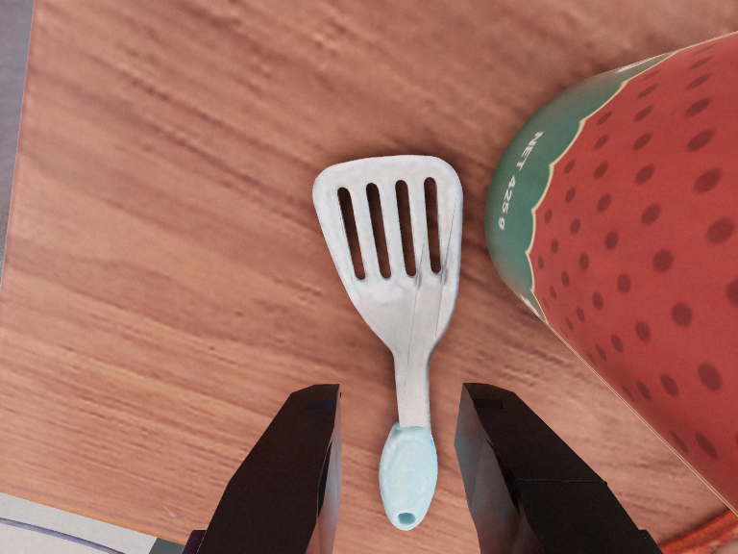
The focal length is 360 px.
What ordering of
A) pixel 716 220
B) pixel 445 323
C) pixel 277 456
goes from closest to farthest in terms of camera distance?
pixel 716 220
pixel 277 456
pixel 445 323

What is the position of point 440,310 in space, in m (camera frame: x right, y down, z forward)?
(0.020, 0.009, 0.102)

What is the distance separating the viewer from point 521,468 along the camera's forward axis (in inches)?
2.42

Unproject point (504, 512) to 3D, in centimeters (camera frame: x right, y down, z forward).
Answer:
(2.3, 4.0, 6.1)

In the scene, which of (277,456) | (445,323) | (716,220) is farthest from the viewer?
(445,323)

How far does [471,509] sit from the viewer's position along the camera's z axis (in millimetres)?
80

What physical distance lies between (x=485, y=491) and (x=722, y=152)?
6.5 centimetres

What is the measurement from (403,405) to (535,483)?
56 mm

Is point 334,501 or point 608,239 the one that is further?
point 334,501

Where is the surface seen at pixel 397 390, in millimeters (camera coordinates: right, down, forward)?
(9, 35, 111)

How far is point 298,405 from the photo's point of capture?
0.08 meters

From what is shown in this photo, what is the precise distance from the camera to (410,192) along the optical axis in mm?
87

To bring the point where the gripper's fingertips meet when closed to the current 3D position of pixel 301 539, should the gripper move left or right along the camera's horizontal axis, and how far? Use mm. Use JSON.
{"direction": "left", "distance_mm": 18}

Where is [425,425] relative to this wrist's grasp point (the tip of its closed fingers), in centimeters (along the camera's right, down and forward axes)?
(1.0, 1.3, 2.1)

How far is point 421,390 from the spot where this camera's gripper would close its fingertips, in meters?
0.02

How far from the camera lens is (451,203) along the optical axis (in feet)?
0.29

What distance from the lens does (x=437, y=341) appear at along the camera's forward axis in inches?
4.22

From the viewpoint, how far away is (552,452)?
6.6 centimetres

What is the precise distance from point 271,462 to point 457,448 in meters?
0.05

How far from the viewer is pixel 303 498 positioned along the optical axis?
0.06 m

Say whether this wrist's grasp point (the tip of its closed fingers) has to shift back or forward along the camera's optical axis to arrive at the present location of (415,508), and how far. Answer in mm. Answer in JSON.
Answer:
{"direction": "forward", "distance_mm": 31}

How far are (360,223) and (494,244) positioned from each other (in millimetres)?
35

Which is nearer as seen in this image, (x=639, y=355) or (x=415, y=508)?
(x=639, y=355)

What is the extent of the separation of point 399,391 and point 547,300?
0.195 ft

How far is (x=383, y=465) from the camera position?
120mm

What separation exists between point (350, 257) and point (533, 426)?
0.06m

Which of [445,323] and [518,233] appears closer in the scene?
[518,233]
